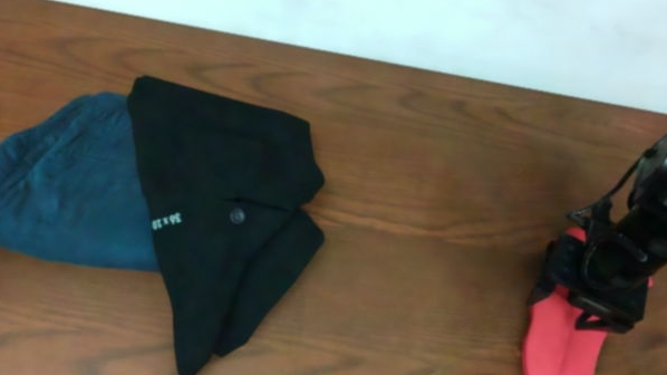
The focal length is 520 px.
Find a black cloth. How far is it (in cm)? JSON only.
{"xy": [224, 217], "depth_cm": 53.8}
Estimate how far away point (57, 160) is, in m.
0.600
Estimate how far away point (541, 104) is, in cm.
91.0
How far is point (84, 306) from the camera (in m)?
0.572
